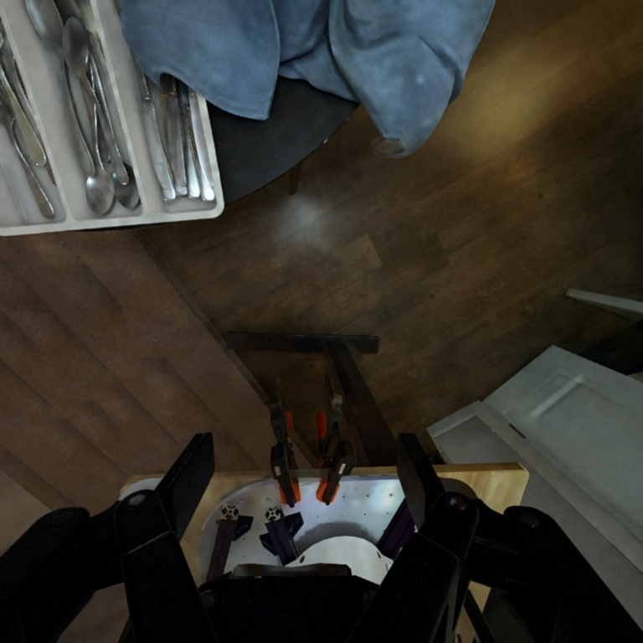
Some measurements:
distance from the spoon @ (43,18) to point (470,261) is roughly 1.34 m
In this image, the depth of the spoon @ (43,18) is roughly 0.33 m.
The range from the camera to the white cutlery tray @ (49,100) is 0.34 m.
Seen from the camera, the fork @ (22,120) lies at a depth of 0.35 m.
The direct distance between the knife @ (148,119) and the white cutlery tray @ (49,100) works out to 0.11 m.
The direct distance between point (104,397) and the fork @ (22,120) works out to 1.20 m.
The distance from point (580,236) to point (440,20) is 1.34 m.
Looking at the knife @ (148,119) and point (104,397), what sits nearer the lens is the knife @ (148,119).
